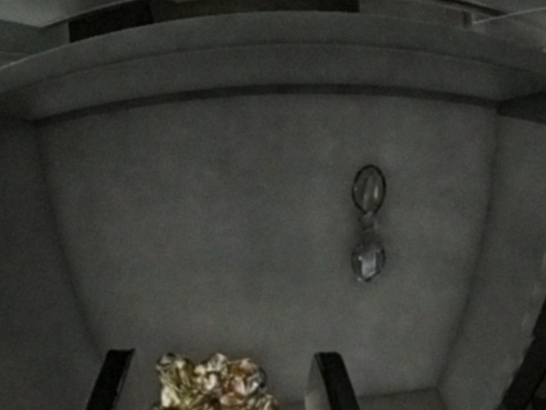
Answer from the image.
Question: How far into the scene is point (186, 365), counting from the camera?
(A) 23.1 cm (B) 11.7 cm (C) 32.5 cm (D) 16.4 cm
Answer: (A) 23.1 cm

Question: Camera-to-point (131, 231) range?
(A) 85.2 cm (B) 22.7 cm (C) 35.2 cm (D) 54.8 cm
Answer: (B) 22.7 cm

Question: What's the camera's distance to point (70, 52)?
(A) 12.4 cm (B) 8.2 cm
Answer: (A) 12.4 cm

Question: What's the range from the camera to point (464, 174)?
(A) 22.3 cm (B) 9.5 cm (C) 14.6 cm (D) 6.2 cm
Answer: (A) 22.3 cm

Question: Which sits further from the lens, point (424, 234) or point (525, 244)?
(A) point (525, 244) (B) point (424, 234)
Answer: (B) point (424, 234)

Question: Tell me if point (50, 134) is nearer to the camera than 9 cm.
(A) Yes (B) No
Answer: (B) No

